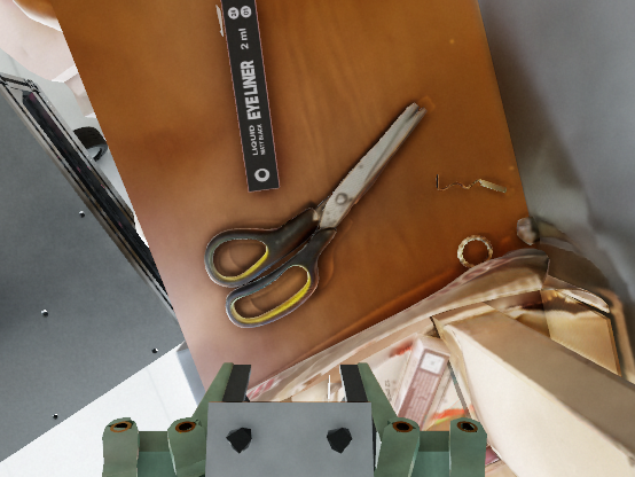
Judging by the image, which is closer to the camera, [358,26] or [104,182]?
[358,26]

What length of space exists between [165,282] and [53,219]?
0.49 metres

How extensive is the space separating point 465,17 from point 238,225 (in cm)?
21.2

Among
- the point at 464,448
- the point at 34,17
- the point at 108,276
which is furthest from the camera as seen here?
the point at 108,276

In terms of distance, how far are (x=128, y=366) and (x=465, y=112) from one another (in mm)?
684

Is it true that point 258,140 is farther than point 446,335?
No

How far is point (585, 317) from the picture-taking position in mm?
285

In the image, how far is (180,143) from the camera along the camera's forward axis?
1.091ft

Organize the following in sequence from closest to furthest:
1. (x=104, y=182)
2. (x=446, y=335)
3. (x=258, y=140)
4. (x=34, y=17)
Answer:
(x=258, y=140), (x=446, y=335), (x=34, y=17), (x=104, y=182)

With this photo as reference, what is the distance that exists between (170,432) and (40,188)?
721 millimetres

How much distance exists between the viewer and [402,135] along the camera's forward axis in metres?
0.32

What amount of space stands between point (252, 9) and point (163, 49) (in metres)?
0.07

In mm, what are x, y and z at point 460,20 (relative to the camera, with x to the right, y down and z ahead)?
(96, -147, 317)

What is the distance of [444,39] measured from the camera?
1.046 ft

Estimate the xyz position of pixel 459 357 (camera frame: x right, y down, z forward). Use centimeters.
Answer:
(10.0, 8.4, 32.5)

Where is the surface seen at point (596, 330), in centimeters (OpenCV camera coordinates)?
(16.4, 5.5, 27.5)

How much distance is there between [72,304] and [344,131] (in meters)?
0.63

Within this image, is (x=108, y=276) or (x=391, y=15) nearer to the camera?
(x=391, y=15)

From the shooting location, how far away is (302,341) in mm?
357

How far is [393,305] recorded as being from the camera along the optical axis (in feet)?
1.15

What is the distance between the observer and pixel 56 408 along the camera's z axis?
0.78 metres

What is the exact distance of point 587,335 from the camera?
28.9 cm

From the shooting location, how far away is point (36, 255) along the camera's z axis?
2.410ft
